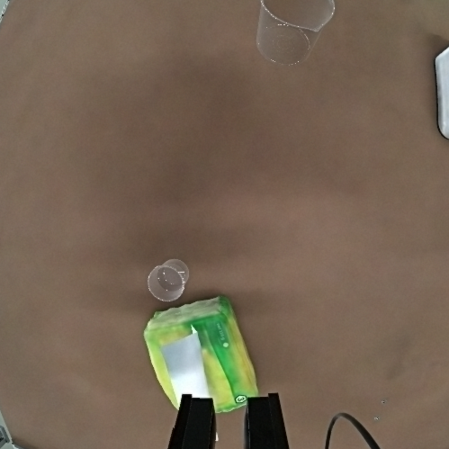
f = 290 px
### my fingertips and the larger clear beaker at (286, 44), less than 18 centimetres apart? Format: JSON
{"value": false}

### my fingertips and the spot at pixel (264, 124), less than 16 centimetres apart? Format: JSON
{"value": false}

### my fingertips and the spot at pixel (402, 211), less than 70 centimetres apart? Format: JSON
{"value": true}

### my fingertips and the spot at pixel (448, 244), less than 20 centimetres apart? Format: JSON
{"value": false}

